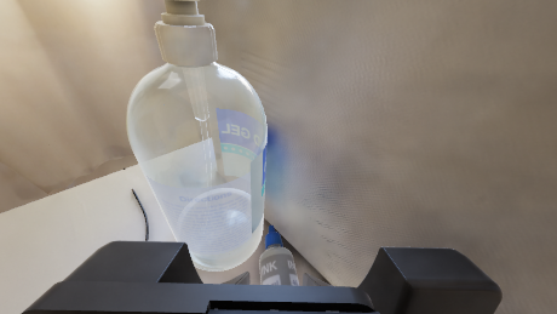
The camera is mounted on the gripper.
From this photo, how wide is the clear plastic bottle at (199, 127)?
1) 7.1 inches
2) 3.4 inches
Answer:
2
